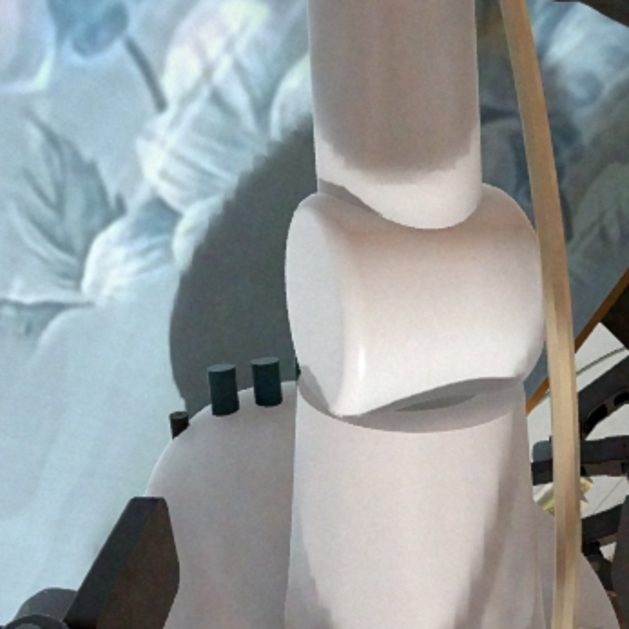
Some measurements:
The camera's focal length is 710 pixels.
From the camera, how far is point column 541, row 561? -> 21.0cm
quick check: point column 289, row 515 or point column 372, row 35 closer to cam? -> Point column 372, row 35
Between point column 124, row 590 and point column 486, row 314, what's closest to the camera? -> Point column 124, row 590
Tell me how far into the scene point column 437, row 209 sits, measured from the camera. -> 13.8cm
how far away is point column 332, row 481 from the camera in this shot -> 15.0cm
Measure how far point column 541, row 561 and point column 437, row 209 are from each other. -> 13.1cm
